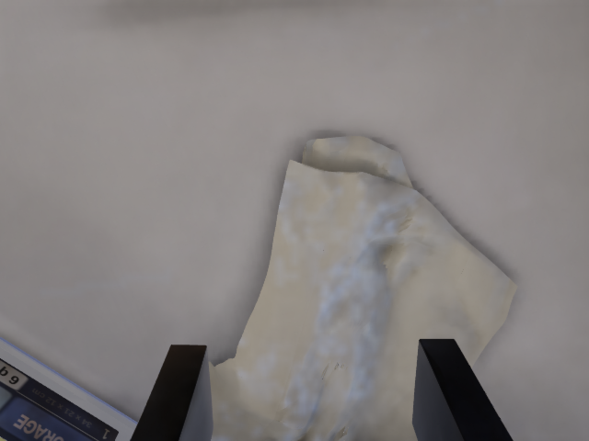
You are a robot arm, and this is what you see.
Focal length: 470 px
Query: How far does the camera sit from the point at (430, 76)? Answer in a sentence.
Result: It's about 205 mm away.
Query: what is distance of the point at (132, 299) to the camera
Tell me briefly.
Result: About 234 mm.
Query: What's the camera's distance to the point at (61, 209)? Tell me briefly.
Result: Approximately 221 mm.
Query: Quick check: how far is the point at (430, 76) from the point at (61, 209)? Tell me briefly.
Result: About 181 mm apart.
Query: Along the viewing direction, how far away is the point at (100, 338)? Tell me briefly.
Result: 240 mm.
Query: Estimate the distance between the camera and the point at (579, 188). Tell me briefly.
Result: Roughly 219 mm from the viewpoint.
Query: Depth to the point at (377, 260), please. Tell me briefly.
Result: 222 mm.
